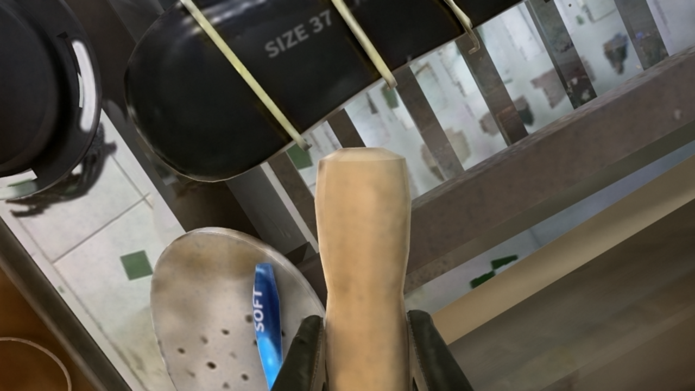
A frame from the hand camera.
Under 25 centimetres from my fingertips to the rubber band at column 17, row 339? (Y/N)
Y
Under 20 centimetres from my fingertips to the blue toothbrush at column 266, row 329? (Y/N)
Y
